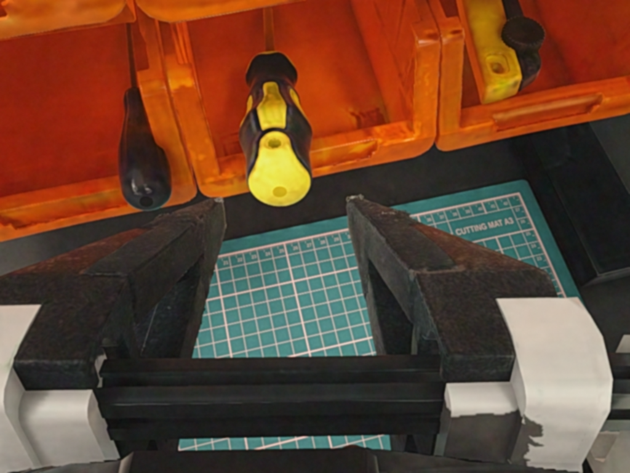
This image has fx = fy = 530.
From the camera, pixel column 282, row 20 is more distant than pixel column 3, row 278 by 20 centimetres.
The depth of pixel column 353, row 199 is 16 centimetres.
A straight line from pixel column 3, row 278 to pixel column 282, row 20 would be 24 centimetres long.
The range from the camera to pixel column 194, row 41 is 29 centimetres.
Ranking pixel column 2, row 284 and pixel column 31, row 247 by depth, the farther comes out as pixel column 31, row 247.
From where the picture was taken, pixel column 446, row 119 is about 22 centimetres away.
